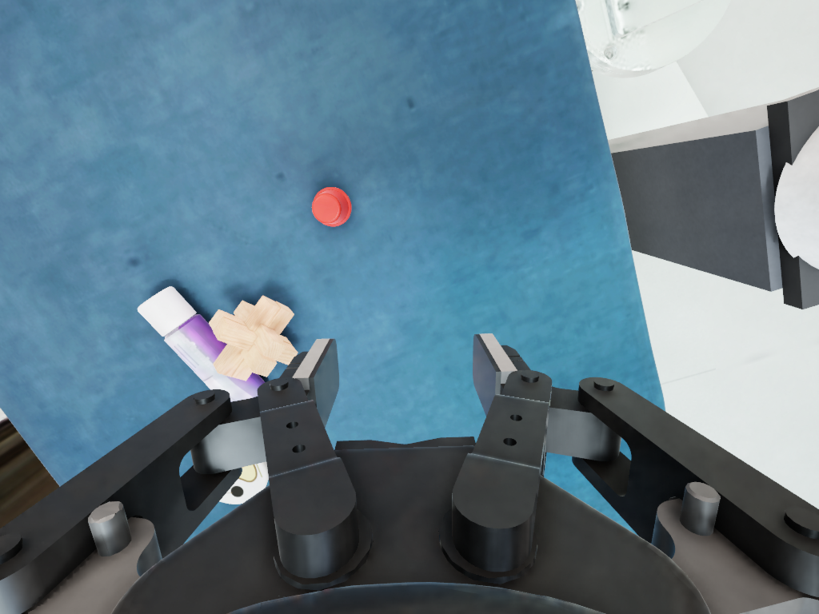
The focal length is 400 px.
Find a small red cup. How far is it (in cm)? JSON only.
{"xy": [325, 205], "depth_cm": 30.6}
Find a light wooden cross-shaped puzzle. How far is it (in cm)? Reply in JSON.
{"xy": [265, 327], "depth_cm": 31.9}
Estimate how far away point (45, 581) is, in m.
0.061
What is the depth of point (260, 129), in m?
0.314
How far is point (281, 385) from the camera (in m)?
0.109
